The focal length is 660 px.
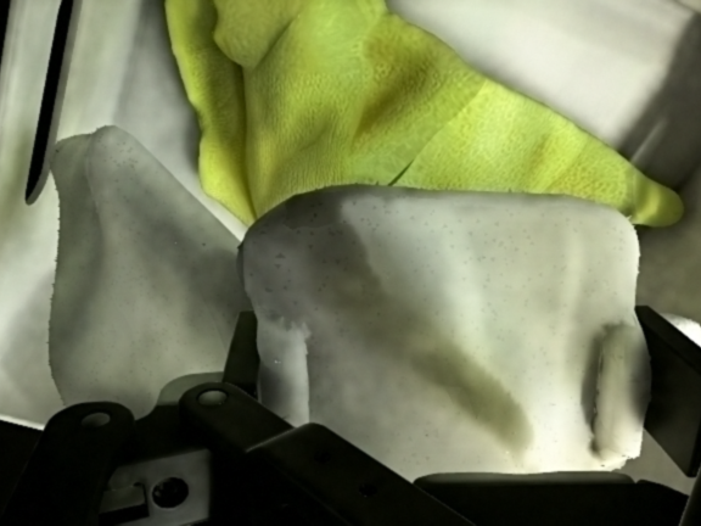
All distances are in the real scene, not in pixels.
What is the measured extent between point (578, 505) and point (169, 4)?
0.332 metres

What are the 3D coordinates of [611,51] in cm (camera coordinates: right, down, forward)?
(15.0, -12.2, 39.4)

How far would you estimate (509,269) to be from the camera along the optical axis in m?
0.136

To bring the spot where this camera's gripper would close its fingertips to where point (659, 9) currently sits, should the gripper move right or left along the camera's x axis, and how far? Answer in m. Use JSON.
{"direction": "right", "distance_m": 0.151}

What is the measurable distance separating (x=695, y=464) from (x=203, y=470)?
93mm

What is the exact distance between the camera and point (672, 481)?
39.3 cm

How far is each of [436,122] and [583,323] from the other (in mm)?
222

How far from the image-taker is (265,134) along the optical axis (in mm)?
368

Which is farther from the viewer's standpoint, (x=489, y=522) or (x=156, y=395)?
(x=156, y=395)

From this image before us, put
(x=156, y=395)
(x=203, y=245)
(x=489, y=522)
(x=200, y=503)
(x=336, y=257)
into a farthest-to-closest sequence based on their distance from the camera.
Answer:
(x=156, y=395), (x=203, y=245), (x=336, y=257), (x=200, y=503), (x=489, y=522)

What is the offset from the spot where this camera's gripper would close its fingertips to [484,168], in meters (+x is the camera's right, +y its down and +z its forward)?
(0.054, -0.069, 0.203)

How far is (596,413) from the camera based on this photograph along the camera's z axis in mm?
153

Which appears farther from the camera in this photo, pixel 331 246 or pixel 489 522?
pixel 331 246

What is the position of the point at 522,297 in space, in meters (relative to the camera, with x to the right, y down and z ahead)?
(0.035, 0.007, 0.137)

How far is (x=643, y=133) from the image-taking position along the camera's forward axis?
1.393ft

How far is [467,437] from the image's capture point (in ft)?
0.416

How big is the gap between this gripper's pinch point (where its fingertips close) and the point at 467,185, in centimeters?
22.0

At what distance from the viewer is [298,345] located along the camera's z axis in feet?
0.424

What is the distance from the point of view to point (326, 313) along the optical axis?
5.24 inches

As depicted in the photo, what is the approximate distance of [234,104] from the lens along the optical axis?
386 millimetres

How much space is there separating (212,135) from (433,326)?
0.940 ft

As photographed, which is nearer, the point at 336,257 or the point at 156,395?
the point at 336,257

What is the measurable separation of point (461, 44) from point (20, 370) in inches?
11.73

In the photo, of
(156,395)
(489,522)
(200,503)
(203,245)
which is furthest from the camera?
(156,395)

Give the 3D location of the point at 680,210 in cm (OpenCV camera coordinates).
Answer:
(20.5, -3.3, 42.8)

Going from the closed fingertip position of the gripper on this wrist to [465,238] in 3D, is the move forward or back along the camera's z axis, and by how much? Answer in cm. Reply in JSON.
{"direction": "back", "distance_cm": 3.9}
